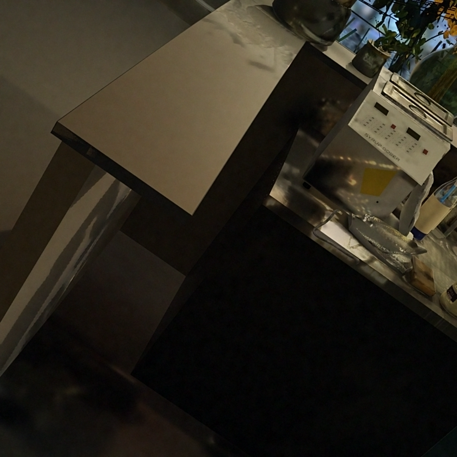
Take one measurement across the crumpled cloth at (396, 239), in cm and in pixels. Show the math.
True size ≈ 21.3 cm
Endpoints: (361, 217), (419, 254)
Size in the image = √((419 - 361)² + (254 - 217)²) = 69 px
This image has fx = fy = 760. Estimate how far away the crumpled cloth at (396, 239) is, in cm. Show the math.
Distance = focal length · true size / size in the image = 760 · 21.3 / 69 = 234.6 cm
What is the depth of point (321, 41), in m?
2.62
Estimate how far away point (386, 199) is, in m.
2.40
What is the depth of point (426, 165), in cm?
224.7
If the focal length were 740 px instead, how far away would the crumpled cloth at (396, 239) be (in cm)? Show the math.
Distance = focal length · true size / size in the image = 740 · 21.3 / 69 = 228.4 cm
